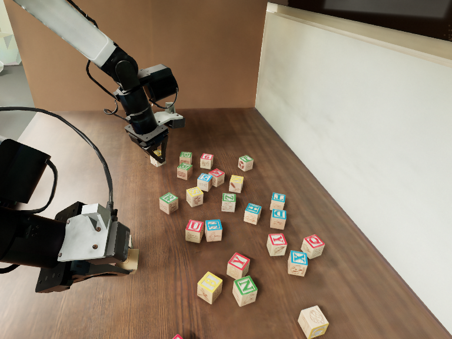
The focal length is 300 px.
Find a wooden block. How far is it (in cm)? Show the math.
Location: (310, 325)
Opposite edges: (306, 309), (320, 335)
Apparent span = sqrt((320 - 306)^2 + (335 - 309)^2) = 30 px
Physical span ≈ 4.3 cm
Distance = focal length * physical span / apparent span = 300 * 4.3 / 30 = 43.0 cm
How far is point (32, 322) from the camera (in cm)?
43.3
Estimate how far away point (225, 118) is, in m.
1.12
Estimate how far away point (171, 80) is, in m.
0.66
